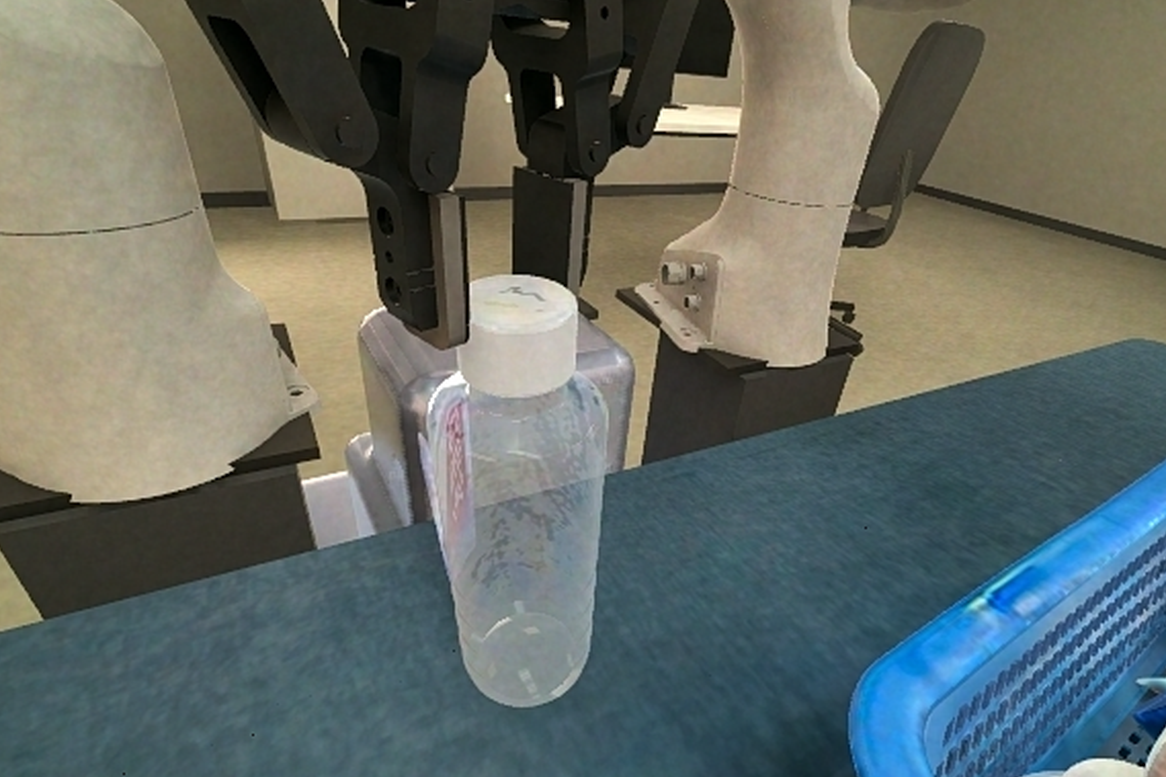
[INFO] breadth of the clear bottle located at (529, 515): 0.054 m
